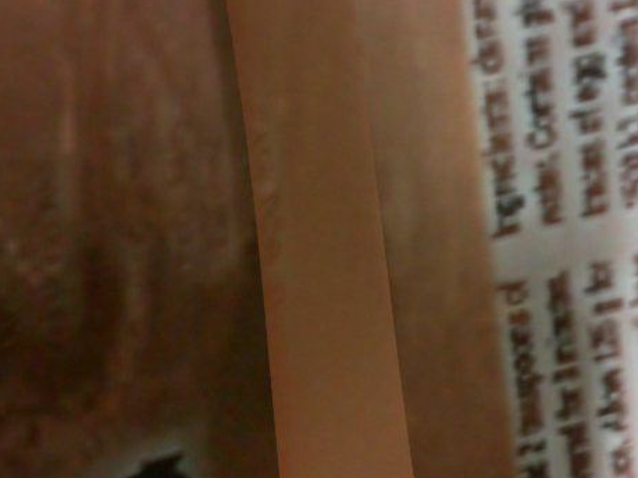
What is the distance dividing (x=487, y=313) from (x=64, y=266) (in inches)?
1.19

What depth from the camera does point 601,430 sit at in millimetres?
88

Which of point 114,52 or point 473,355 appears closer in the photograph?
point 114,52

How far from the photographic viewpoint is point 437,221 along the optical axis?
0.269 feet

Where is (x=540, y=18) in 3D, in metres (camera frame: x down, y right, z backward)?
(-0.014, 0.014, -0.080)

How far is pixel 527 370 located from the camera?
86 mm

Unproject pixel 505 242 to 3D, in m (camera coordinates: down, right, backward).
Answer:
(0.000, 0.012, -0.084)

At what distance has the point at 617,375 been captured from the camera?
87mm

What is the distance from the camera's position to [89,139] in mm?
64

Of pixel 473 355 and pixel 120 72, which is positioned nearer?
pixel 120 72

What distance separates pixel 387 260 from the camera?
0.267 ft

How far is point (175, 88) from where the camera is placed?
67 millimetres

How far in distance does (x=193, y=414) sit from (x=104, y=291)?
0.43 inches

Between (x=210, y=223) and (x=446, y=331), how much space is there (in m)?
0.020

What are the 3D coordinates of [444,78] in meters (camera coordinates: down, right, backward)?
(-0.010, 0.008, -0.079)

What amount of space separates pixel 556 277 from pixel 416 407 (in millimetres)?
13

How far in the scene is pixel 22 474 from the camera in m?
0.072

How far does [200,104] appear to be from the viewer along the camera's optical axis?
0.069m

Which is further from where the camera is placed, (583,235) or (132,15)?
(583,235)

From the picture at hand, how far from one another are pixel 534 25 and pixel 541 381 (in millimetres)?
24
